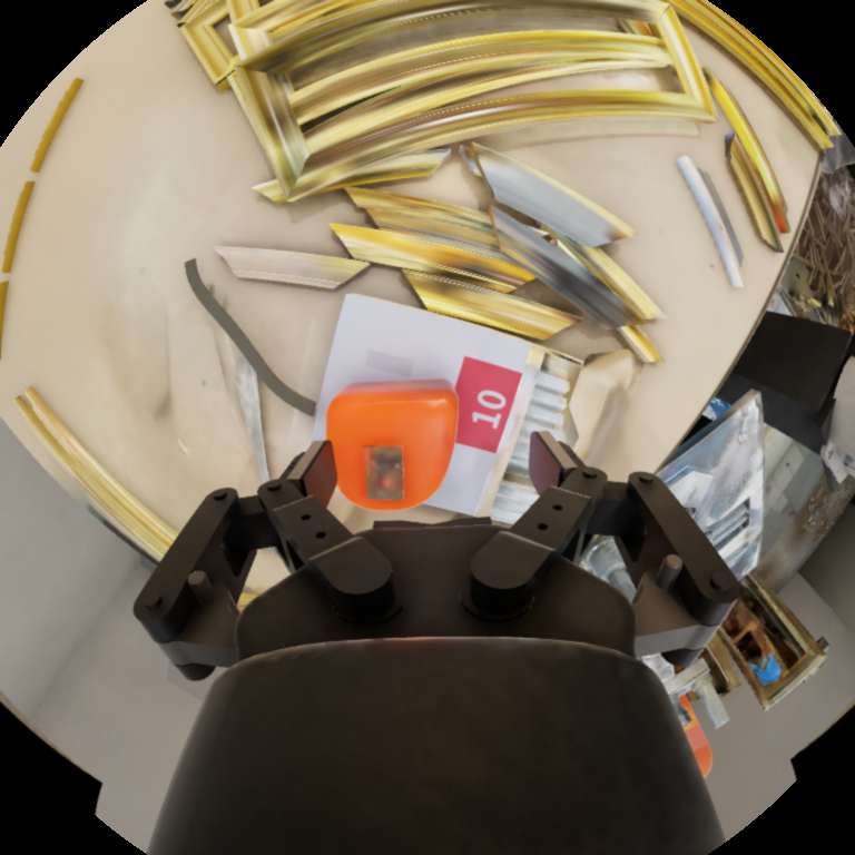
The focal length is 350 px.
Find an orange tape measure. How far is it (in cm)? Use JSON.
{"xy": [375, 430], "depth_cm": 17.5}
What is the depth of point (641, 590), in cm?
6.7
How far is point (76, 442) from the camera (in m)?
0.25
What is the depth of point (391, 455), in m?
0.18
